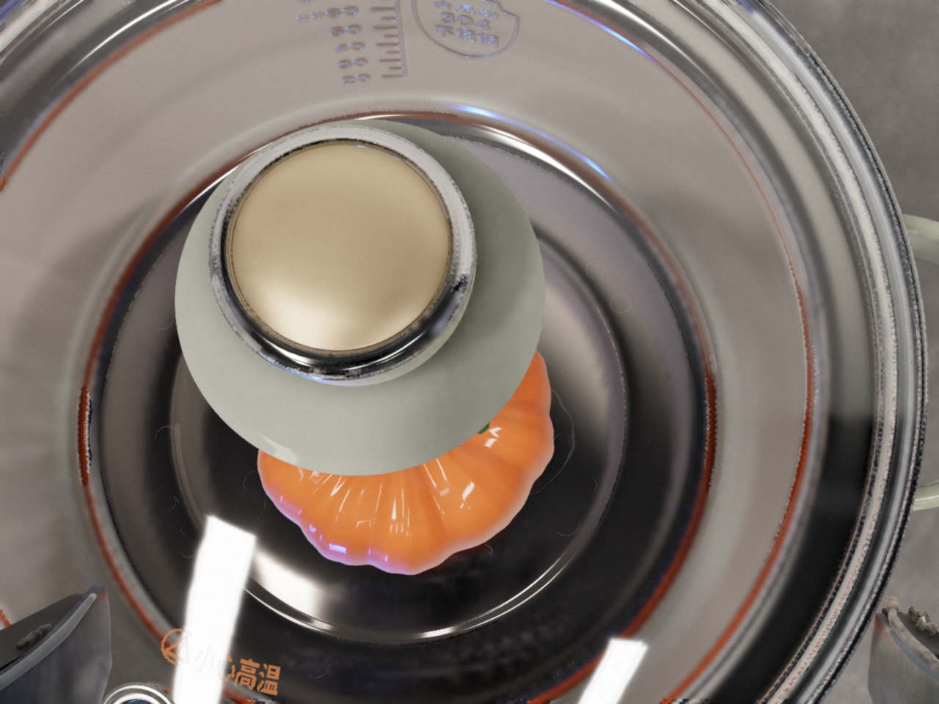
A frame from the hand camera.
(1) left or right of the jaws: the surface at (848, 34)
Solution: I'm going with right.
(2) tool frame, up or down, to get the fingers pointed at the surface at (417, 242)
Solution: It's up.
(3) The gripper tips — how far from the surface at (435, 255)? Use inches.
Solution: Around 2.9 in, I'd say.
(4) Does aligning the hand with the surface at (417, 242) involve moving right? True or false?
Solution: false
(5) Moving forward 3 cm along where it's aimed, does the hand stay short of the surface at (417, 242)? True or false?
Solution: true
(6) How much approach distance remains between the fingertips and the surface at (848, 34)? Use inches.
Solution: Around 12.2 in forward.
